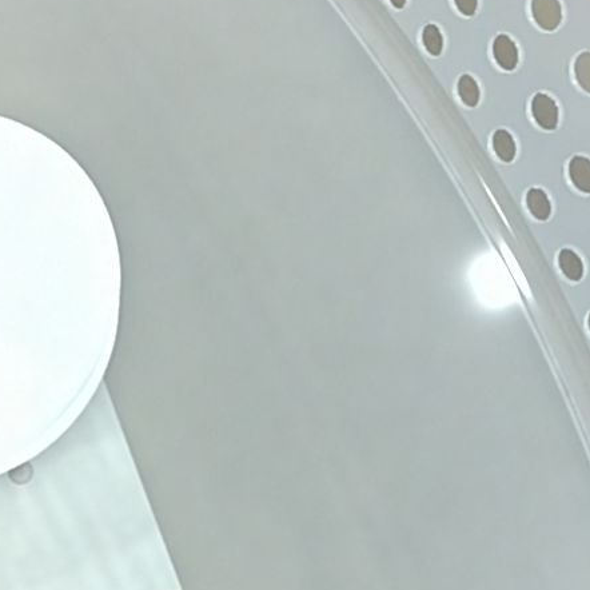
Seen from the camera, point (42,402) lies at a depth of 2.9 inches.
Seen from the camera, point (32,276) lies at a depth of 3.0 inches.
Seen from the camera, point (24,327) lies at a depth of 3.0 inches.
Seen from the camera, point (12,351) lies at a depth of 2.9 inches.
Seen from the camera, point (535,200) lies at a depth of 5.1 inches.
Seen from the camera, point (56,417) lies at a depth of 2.9 inches.
